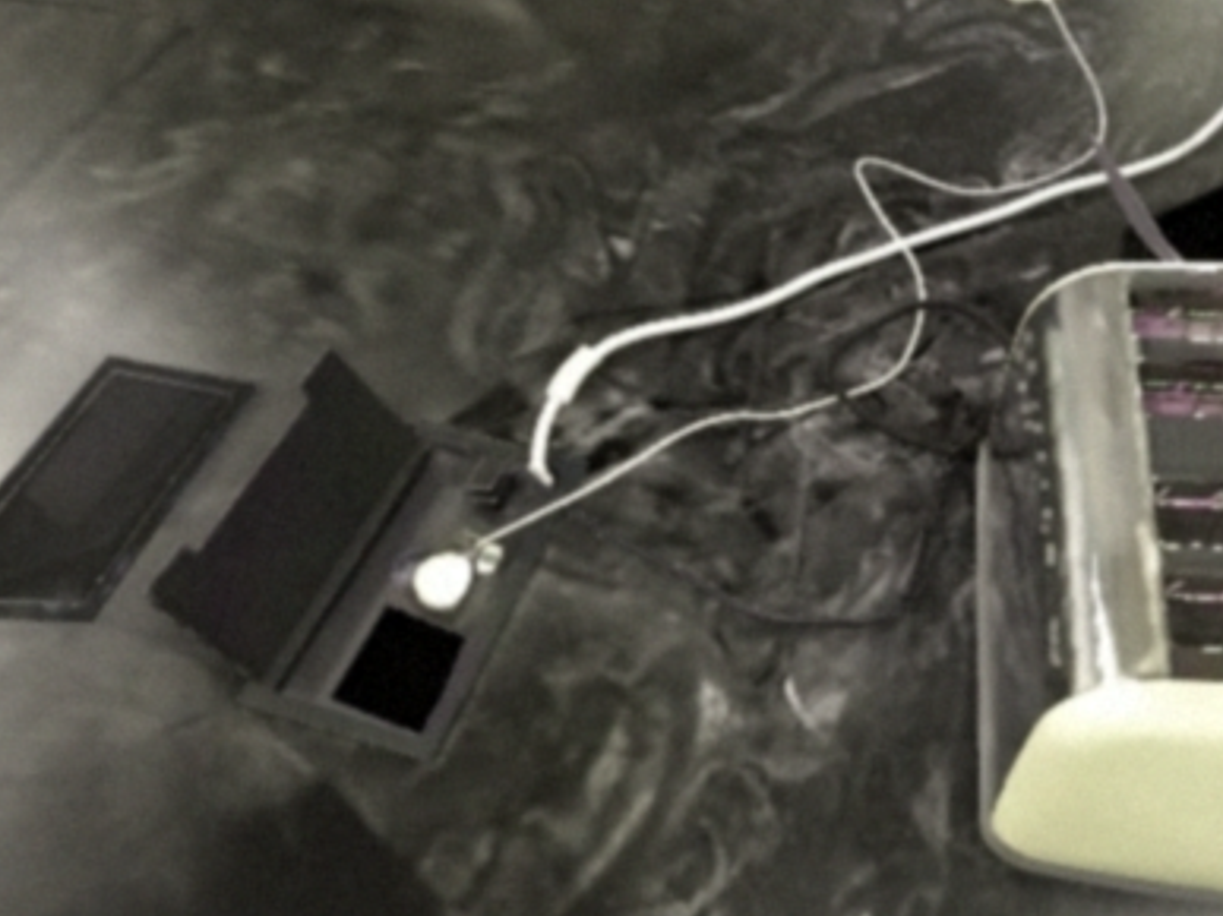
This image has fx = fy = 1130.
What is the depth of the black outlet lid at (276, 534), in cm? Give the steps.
Real span ≈ 19.4 cm
Opposite edges: (199, 639), (379, 397)
Apparent span = √((379 − 199)² + (639 − 397)²) = 302 px
Depth = focal length × real span / apparent span = 1130 × 19.4 / 302 = 72.6 cm
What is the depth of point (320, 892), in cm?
59.0
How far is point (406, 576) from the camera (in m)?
0.720
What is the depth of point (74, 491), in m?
0.760
